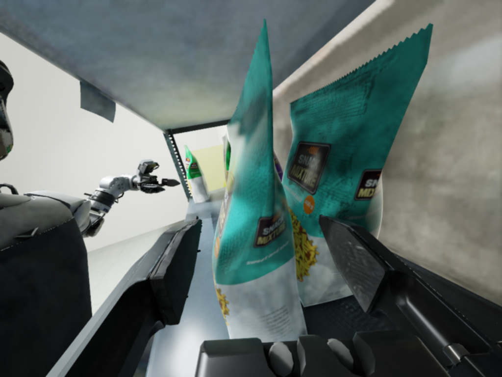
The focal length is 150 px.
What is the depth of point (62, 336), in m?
0.21
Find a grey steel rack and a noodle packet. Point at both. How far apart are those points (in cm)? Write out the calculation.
Grey steel rack: at (177, 167), depth ≈ 81.6 cm
Noodle packet: at (194, 174), depth ≈ 69.3 cm
Gap in the image plane ≈ 14.8 cm
Depth gap = 81.6 − 69.3 = 12.3 cm
Straight-line distance = √(gap in the image plane² + depth gap²) = √(14.8² + 12.3²) = 19.2 cm
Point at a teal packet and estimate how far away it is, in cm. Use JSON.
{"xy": [271, 316], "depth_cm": 13.4}
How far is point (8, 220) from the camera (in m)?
0.18
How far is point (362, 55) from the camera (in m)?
0.24
